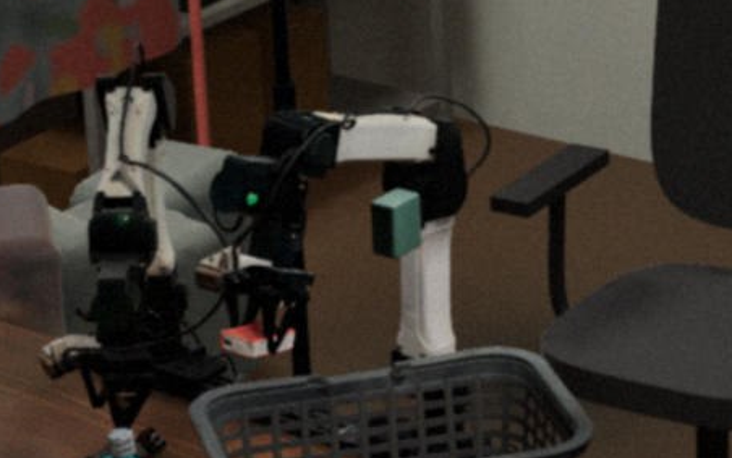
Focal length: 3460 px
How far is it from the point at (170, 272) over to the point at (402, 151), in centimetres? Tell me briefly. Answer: roughly 56cm
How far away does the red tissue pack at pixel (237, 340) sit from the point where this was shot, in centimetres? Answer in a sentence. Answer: It's roughly 416cm from the lens.
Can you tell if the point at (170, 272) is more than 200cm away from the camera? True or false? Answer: True
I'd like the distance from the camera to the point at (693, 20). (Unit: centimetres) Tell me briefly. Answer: Around 565cm.
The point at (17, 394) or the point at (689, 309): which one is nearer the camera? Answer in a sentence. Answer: The point at (17, 394) sits closer.
